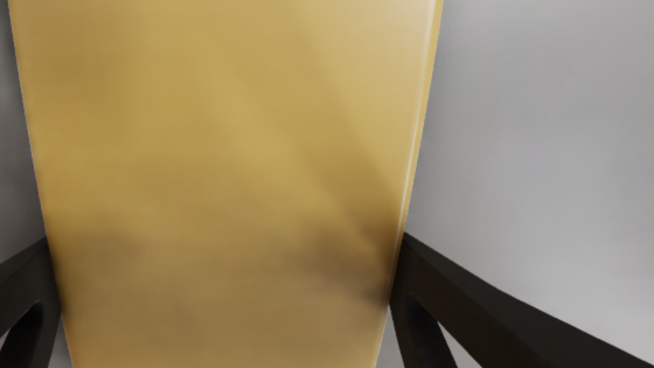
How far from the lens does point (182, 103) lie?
0.263 feet

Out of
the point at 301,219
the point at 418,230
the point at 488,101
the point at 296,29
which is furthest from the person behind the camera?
the point at 418,230

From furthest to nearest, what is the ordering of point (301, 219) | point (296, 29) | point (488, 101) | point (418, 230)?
1. point (418, 230)
2. point (488, 101)
3. point (301, 219)
4. point (296, 29)

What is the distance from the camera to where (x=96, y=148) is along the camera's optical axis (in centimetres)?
8.2

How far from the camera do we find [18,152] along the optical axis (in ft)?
0.34

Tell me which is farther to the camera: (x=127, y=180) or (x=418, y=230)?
(x=418, y=230)

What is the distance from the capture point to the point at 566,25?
0.382ft

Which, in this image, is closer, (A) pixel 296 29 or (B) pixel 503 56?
(A) pixel 296 29

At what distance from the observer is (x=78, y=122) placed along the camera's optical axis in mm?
78

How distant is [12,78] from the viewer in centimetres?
9.4

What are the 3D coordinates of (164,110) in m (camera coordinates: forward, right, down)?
(0.080, -0.030, -0.013)

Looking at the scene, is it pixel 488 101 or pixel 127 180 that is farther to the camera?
pixel 488 101

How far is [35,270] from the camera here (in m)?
0.09

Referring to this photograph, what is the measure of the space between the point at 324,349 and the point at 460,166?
0.06 meters

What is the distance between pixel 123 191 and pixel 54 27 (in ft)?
0.11

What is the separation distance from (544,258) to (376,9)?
0.11 meters

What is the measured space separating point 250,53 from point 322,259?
0.164ft

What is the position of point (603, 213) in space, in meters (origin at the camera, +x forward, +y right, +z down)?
(0.155, 0.079, 0.007)

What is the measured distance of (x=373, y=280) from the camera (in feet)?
0.37

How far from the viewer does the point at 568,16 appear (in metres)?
0.12

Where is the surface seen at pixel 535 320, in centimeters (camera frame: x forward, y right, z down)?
(7.8, 3.0, 2.0)

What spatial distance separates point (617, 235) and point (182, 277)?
0.13 meters

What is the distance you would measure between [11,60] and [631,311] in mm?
207
